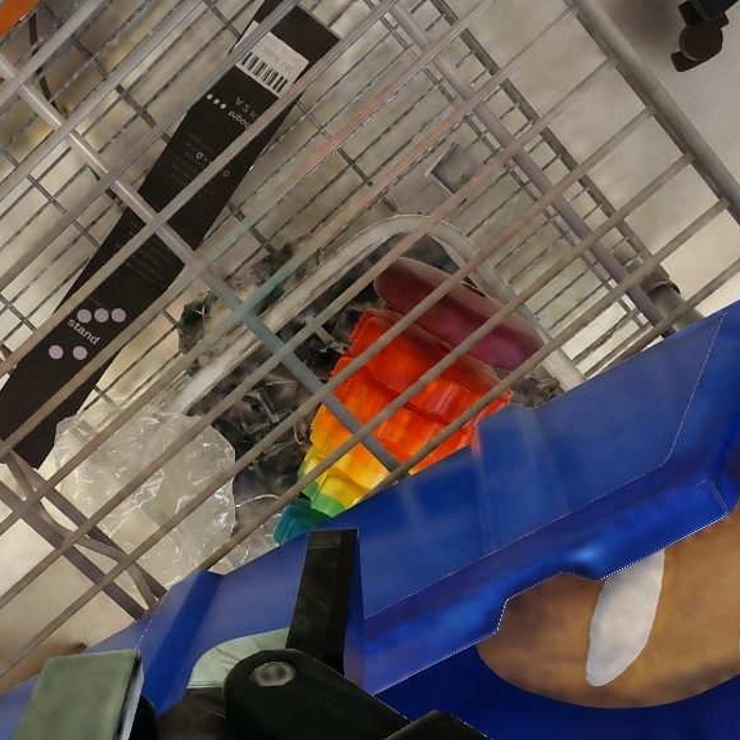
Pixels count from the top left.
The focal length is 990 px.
(1) I need to point straight at point x=253, y=125. How much left/right, how much up/down in inches?
Solution: 3.3 to the left and 2.5 up
(2) I need to point straight at point x=195, y=181. How much left/right, how much up/down in inches?
Solution: 4.1 to the left and 1.8 up
(3) How far is point x=253, y=125 beyond where the jaws currently end, along the gripper axis in inches? Digits only.
Solution: 6.7
(4) Work out how far point x=195, y=181 is from the camera's viewpoint. (in inches) Digits only.
Solution: 12.6
